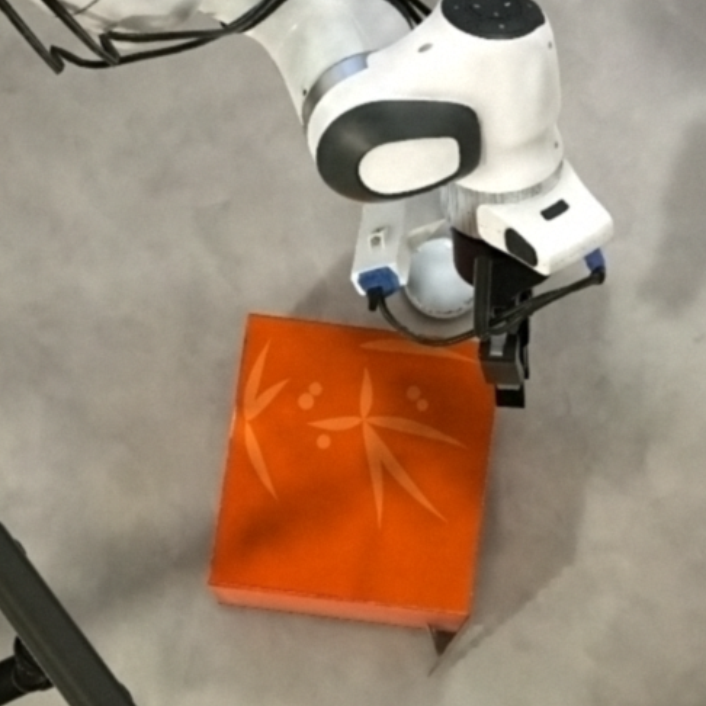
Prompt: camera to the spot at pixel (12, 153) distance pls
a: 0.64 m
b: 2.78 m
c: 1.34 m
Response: b

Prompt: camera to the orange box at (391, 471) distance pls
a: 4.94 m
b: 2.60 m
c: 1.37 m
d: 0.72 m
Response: b

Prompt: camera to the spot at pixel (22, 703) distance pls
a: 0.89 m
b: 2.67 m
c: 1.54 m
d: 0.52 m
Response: b

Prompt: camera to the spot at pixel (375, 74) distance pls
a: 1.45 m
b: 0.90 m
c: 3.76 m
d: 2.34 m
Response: d

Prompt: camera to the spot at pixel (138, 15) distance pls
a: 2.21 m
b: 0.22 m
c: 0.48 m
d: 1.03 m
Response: a

